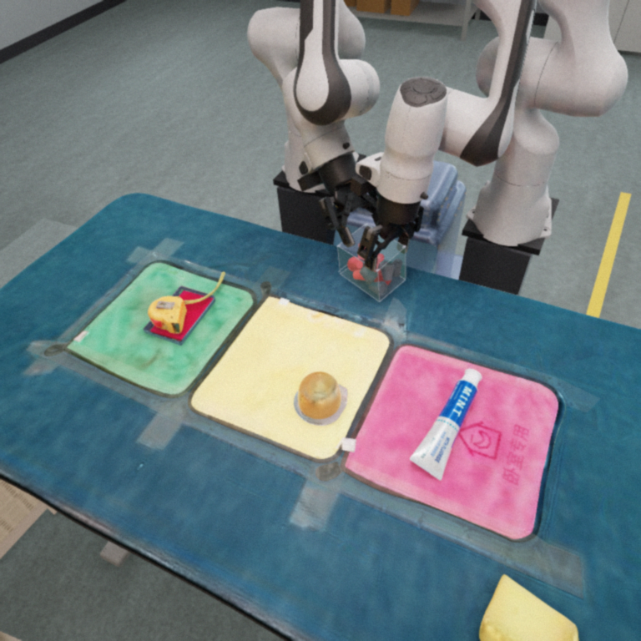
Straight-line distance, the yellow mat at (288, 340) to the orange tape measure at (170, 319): 22.2 centimeters.
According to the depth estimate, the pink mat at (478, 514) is 74.1 centimeters from the camera.
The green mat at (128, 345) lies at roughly 99.1 centimeters from the camera.
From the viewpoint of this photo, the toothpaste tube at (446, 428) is 80.2 centimeters away.
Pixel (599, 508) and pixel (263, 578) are 48.7 centimeters apart.
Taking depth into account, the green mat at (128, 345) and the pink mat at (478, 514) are 68.3 centimeters apart.
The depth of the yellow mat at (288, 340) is 98.1 centimeters.
